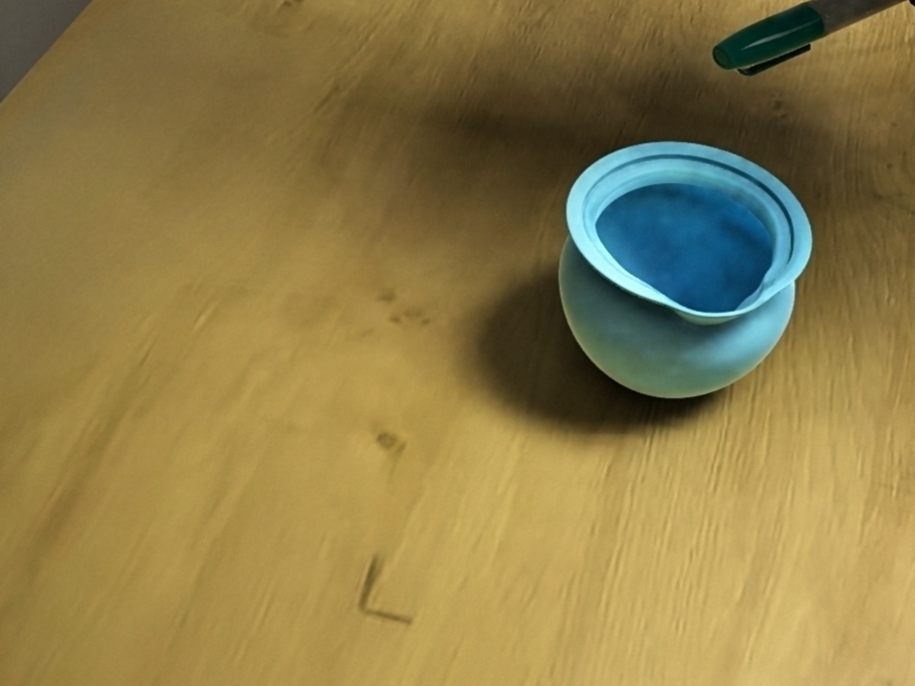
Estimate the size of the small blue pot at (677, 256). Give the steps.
Actual size ~ 11.2 cm
Opposite edges: (636, 391), (713, 147)
Size in the image = sqrt((713 - 636)**2 + (391 - 147)**2) = 256 px
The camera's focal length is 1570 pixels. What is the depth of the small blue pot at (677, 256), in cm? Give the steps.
Depth = focal length * actual size / size in the image = 1570 * 11.2 / 256 = 68.7 cm
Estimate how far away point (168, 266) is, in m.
0.69
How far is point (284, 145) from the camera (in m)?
0.75
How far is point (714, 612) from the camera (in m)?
0.60
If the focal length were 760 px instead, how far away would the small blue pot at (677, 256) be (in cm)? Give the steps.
Depth = focal length * actual size / size in the image = 760 * 11.2 / 256 = 33.2 cm
